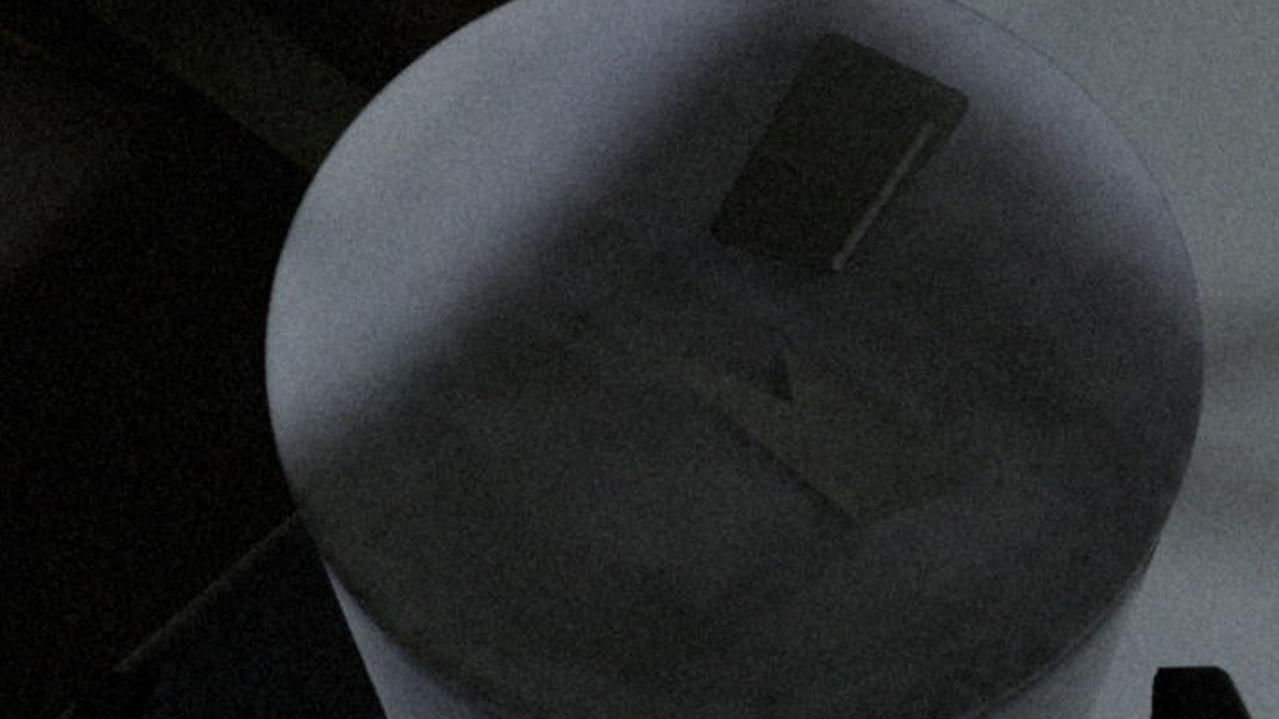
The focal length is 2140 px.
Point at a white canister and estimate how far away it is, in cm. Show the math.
Location: (827, 589)
Edges: (281, 466), (1188, 466)
Apparent span = 1188 - 281 = 907 px
Real span: about 7.9 cm
Depth = focal length * real span / apparent span = 2140 * 7.9 / 907 = 18.6 cm
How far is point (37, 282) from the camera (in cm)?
142.9
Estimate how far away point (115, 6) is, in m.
1.506
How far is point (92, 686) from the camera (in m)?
0.182
